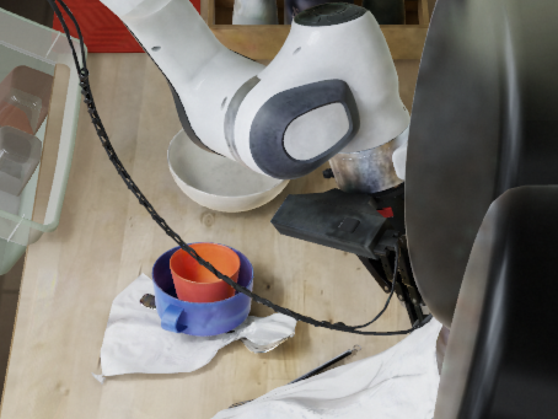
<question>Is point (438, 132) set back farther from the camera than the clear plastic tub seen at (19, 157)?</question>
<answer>Nope.</answer>
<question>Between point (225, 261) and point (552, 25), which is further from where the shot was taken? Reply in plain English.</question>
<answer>That would be point (225, 261).</answer>
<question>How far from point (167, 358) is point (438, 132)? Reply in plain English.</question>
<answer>Straight line: 0.93 m.</answer>
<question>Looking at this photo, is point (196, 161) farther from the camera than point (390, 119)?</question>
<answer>Yep.</answer>
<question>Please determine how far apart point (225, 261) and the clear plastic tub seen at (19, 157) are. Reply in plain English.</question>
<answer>Just about 0.32 m.</answer>
